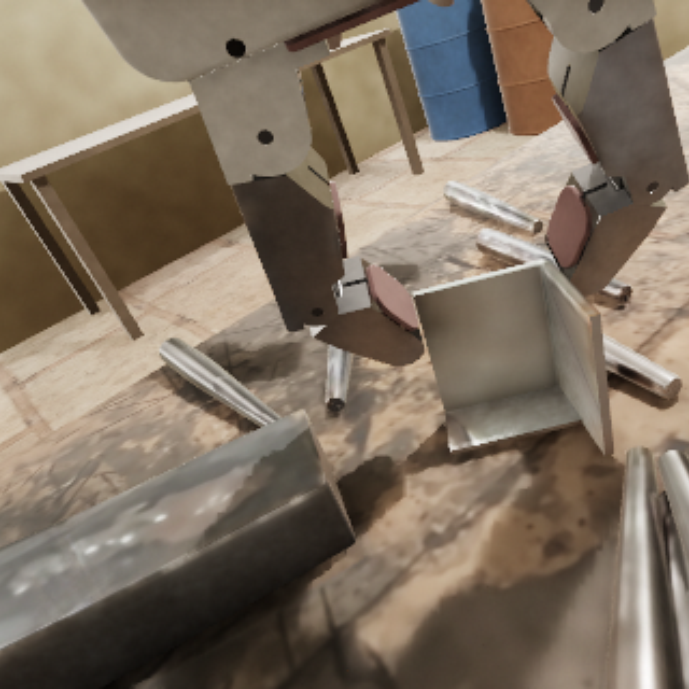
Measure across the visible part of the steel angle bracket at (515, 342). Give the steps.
Physical span ≈ 8.2 cm
Endpoints: (498, 271), (537, 434)
Apparent span = sqrt((537 - 498)^2 + (434 - 271)^2) = 168 px
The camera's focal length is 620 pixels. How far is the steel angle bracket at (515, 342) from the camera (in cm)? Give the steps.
Depth = focal length * physical span / apparent span = 620 * 8.2 / 168 = 30.3 cm
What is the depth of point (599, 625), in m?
0.216
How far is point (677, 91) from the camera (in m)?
0.737
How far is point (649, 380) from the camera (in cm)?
30.1
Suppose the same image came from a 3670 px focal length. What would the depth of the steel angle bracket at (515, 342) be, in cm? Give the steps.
Depth = focal length * physical span / apparent span = 3670 * 8.2 / 168 = 179.1 cm
